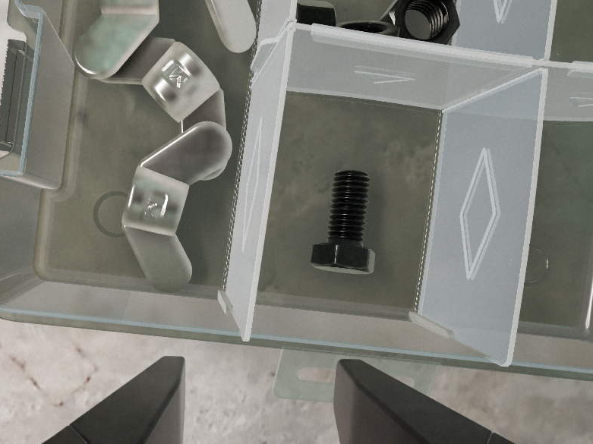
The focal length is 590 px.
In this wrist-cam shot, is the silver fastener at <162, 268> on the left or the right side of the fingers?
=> The silver fastener at <162, 268>? left.
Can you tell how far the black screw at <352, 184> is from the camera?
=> Somewhere near 181 mm.
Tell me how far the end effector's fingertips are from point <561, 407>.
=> About 153 mm.
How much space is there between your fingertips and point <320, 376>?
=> The gap is 95 mm.
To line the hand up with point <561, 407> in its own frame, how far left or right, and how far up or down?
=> The gripper should go 114 mm right and 57 mm down.
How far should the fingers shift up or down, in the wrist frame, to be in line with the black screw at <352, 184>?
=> Go 24 mm up.
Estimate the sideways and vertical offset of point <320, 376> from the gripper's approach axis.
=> To center point <320, 376> on the tool axis, the gripper moves 27 mm right and 42 mm down.
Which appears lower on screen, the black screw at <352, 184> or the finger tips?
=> The finger tips are lower in the image.
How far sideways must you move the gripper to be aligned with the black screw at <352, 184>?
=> 34 mm right or so.
